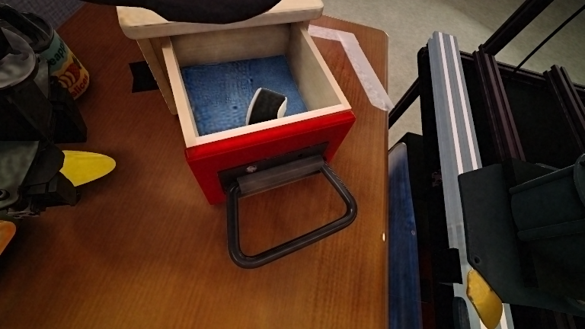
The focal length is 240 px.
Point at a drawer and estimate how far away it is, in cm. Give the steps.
Location: (222, 162)
Endpoints: (185, 157), (355, 120)
Apparent size = √((355 - 185)² + (157 - 120)²) = 174 px
Physical size ≈ 11.2 cm
Distance from the camera = focal length · physical size / apparent size = 240 · 11.2 / 174 = 15.4 cm
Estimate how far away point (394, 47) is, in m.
1.44
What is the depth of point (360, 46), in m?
0.34
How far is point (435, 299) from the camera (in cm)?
24.7
